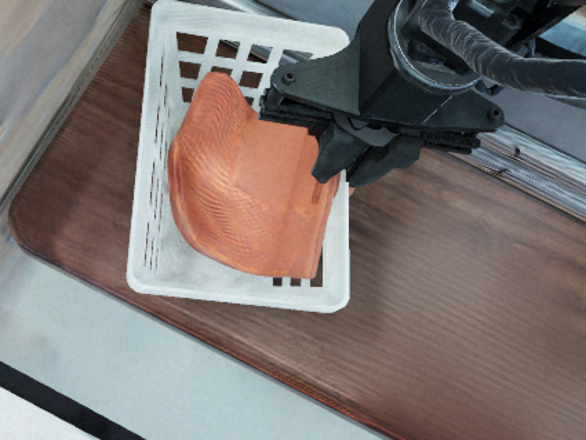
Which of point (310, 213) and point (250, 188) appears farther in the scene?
point (250, 188)

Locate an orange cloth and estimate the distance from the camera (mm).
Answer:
[261,189], 404 mm

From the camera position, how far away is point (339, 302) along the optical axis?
1.148 feet

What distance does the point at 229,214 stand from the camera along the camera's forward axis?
40.6cm

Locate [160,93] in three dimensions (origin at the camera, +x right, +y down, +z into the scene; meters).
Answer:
(-0.065, -0.062, 0.380)

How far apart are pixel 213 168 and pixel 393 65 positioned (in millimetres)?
150

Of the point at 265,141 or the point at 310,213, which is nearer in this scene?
the point at 310,213

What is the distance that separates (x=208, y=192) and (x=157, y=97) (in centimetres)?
6.2

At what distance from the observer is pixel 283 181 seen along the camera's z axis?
401 mm

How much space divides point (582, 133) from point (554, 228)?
0.070 meters

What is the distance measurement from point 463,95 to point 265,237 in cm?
12.3

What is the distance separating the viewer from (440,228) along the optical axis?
1.529ft

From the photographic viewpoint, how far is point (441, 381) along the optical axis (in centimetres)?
43.5

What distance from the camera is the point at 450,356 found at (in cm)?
44.1

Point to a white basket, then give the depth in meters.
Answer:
[228, 284], 0.404 meters

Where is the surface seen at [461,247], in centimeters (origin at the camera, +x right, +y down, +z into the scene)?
(9.7, 1.7, 46.4)

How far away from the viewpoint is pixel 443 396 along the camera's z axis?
1.419 ft

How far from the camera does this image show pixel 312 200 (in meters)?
0.381
